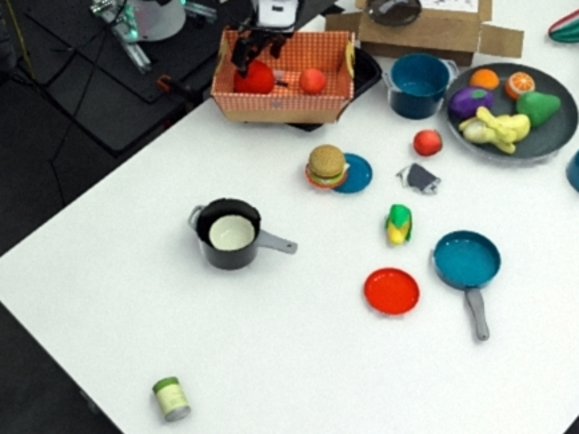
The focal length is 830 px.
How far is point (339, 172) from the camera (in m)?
1.562
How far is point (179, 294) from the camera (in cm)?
149.7
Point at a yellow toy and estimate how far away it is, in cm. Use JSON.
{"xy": [476, 128], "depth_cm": 158.1}
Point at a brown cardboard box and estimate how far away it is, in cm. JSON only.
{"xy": [451, 26], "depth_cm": 165.7}
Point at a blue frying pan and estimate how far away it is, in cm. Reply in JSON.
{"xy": [470, 270], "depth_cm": 146.7}
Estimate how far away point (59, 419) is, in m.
2.190
